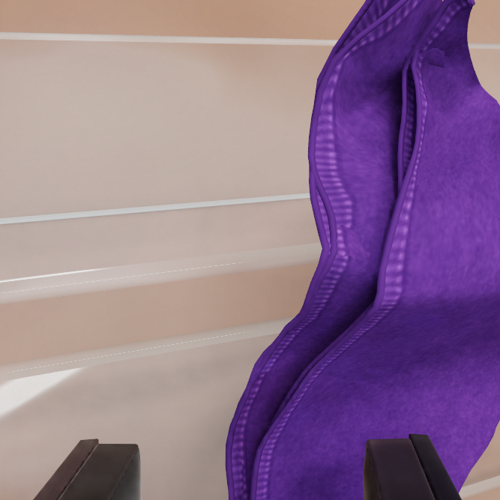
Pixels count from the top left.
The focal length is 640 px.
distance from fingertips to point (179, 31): 26.3 centimeters
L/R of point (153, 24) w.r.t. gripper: left
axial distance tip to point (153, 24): 20.4 centimeters
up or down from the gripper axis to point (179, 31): up
